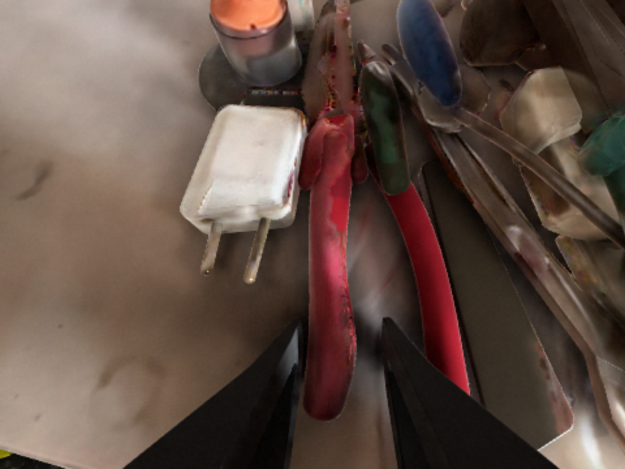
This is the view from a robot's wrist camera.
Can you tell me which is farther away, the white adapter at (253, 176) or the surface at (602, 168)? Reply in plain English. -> The more distant is the white adapter at (253, 176).
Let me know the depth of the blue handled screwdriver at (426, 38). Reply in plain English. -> It's 0.127 m away.
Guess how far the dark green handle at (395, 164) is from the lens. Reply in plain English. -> Close to 0.112 m.
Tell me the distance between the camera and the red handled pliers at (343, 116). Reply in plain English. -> The depth is 0.128 m.
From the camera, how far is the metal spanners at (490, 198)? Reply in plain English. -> The camera is 0.110 m from the metal spanners at (490, 198).
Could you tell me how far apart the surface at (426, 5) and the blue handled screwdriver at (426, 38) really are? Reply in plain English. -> About 0.034 m, straight-line.
